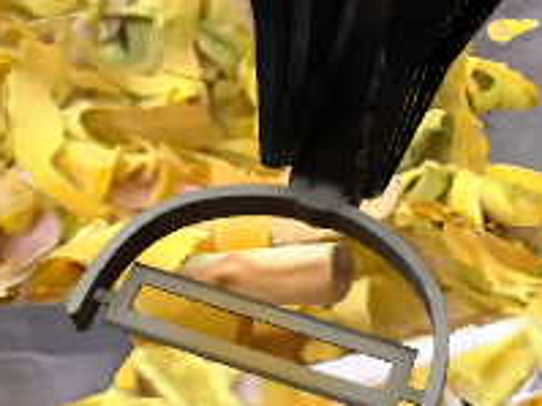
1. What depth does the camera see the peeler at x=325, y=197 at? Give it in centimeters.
25.9cm.
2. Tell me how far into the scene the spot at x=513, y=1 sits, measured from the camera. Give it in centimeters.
128.9cm.
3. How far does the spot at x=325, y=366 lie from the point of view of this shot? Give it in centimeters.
47.2cm.
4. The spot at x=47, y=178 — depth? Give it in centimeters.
65.8cm.
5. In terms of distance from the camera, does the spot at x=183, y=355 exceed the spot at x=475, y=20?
Yes.
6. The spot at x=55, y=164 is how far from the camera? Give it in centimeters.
67.3cm.
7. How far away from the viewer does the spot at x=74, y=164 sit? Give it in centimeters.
67.9cm.
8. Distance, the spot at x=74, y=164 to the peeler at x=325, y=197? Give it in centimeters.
43.9cm.
